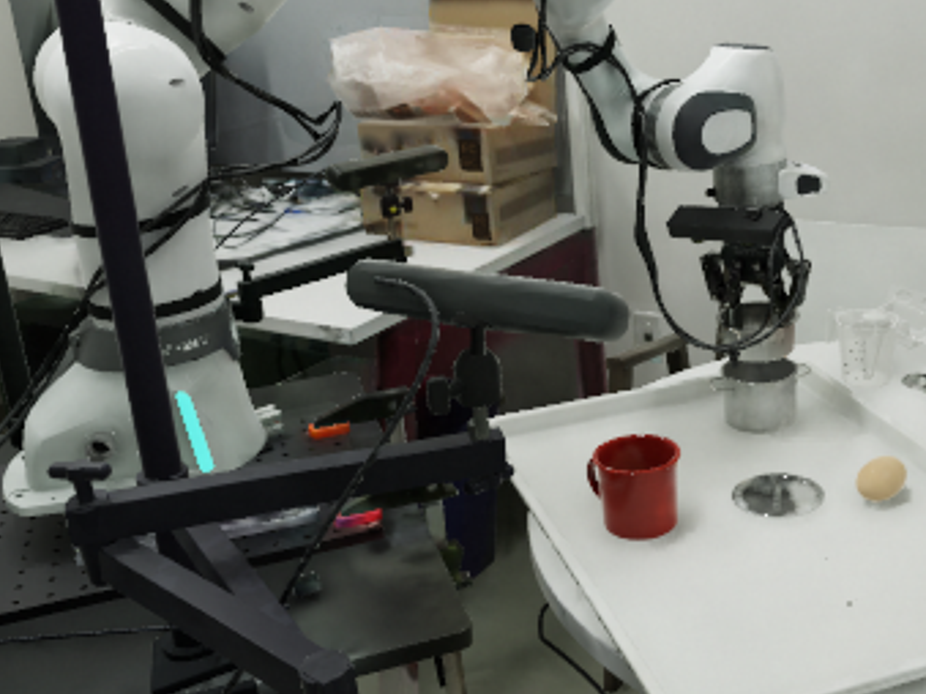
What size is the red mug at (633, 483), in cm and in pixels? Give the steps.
Physical span: about 11.5 cm
Edge pixels: (633, 435), (633, 540)
Apparent span = 540 - 435 = 105 px
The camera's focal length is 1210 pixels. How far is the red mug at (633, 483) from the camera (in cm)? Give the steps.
Distance = focal length * physical span / apparent span = 1210 * 11.5 / 105 = 132.5 cm
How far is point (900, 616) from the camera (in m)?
1.082
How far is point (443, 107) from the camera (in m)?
2.364
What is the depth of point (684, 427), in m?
1.492
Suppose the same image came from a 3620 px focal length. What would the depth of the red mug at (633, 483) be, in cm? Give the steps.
Distance = focal length * physical span / apparent span = 3620 * 11.5 / 105 = 396.5 cm
